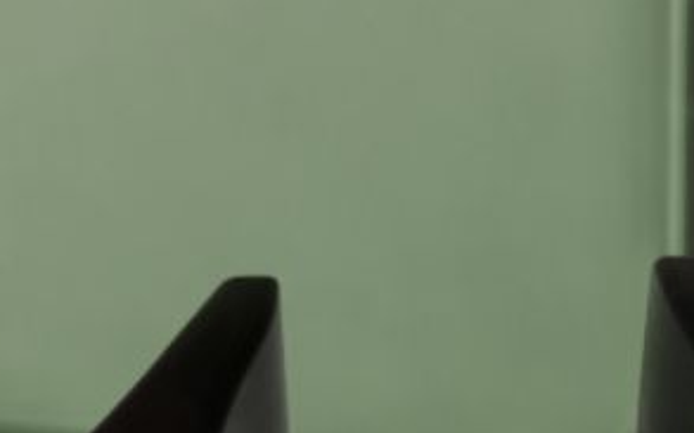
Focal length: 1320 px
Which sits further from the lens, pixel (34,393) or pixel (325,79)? Pixel (34,393)
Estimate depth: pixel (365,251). ~276 millimeters
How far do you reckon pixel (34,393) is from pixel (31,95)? ~71 millimeters
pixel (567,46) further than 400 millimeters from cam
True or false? False
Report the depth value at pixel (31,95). ~291 millimeters
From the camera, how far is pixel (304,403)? ~291 millimeters
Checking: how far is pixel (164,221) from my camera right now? ~289 millimeters
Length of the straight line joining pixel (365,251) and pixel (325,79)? ~37 millimeters
